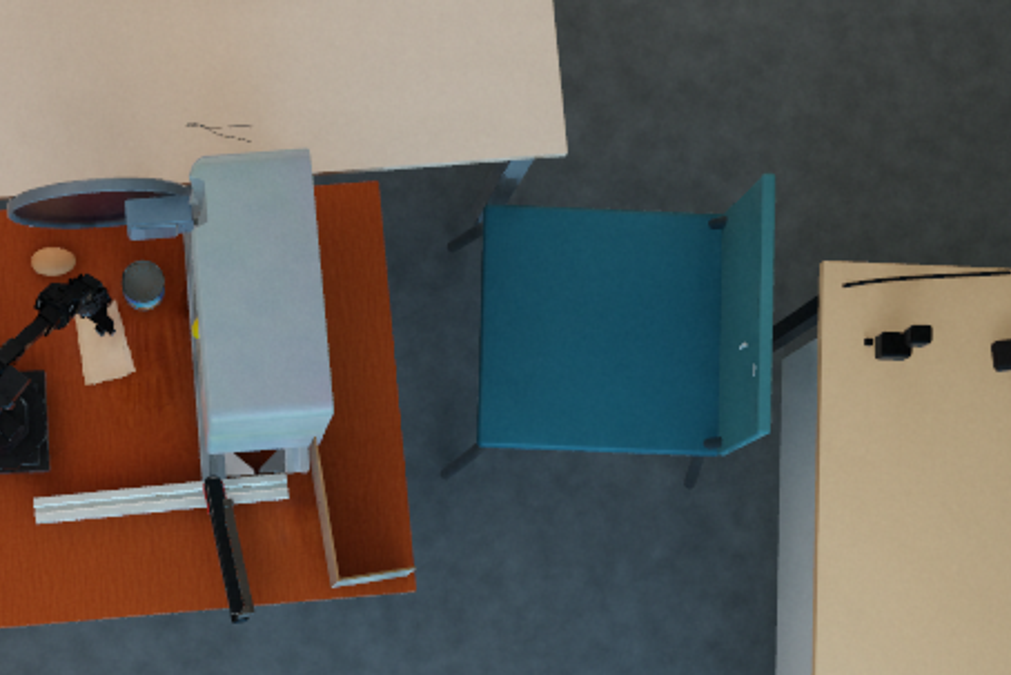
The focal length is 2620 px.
Any idea how wide the washing machine near (237,281) is? Tell me briefly.
About 0.18 m.

How far into the scene is the washing machine near (237,281), counting from the camera? Answer in a sentence.
The depth is 3.71 m.

I want to know how far the washing machine near (237,281) is from the washing machine door near (130,206). Answer in a sentence.
That's roughly 0.28 m.

Guess how far the washing machine door is from the lens. Tell me briefly.
About 3.90 m.

